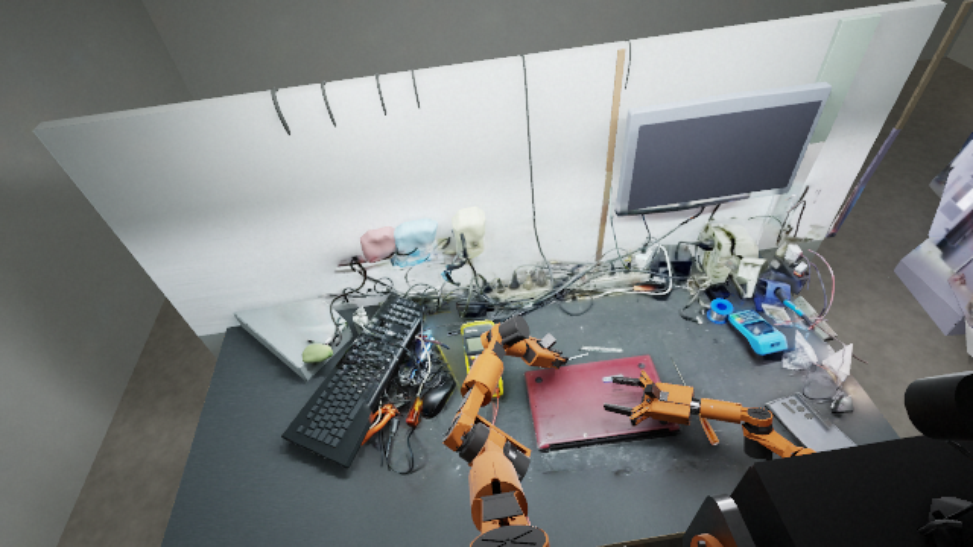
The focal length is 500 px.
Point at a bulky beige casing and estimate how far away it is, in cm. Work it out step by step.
Pixel: (733, 239)
Opposite edges: (712, 223), (744, 284)
Apparent size = sqrt((744 - 712)^2 + (284 - 223)^2) = 69 px
Real size ≈ 21.6 cm
Distance from the camera = focal length * real size / apparent size = 500 * 21.6 / 69 = 156.5 cm
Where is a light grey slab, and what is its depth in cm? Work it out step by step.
Pixel: (289, 331)
Opposite edges: (269, 350), (316, 299)
Apparent size = sqrt((316 - 269)^2 + (350 - 299)^2) = 69 px
Real size ≈ 19.6 cm
Distance from the camera = focal length * real size / apparent size = 500 * 19.6 / 69 = 142.0 cm
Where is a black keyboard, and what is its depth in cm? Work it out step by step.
Pixel: (362, 391)
Opposite edges: (314, 453), (394, 294)
Apparent size = sqrt((394 - 314)^2 + (453 - 294)^2) = 178 px
Real size ≈ 46.7 cm
Distance from the camera = focal length * real size / apparent size = 500 * 46.7 / 178 = 131.2 cm
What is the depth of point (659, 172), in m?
1.269
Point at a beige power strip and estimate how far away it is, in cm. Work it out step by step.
Pixel: (545, 286)
Opposite edges: (483, 290), (550, 281)
Apparent size = sqrt((550 - 483)^2 + (290 - 281)^2) = 68 px
Real size ≈ 20.9 cm
Distance from the camera = focal length * real size / apparent size = 500 * 20.9 / 68 = 153.7 cm
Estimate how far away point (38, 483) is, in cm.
184.4
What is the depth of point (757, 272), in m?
1.449
